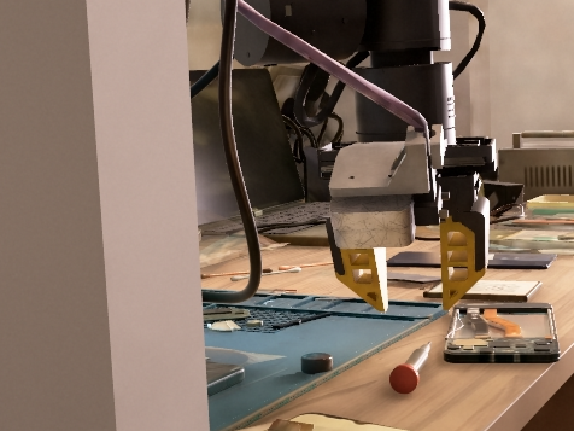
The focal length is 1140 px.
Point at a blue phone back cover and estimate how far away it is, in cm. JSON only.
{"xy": [534, 261], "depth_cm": 103.5}
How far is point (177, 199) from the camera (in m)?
0.319
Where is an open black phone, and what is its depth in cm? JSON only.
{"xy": [478, 324], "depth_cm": 77.0}
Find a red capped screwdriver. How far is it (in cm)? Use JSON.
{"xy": [406, 371], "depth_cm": 63.9}
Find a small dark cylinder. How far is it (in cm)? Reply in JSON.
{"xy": [317, 359], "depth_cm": 67.8}
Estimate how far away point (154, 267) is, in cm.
31.0
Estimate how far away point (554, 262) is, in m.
1.051
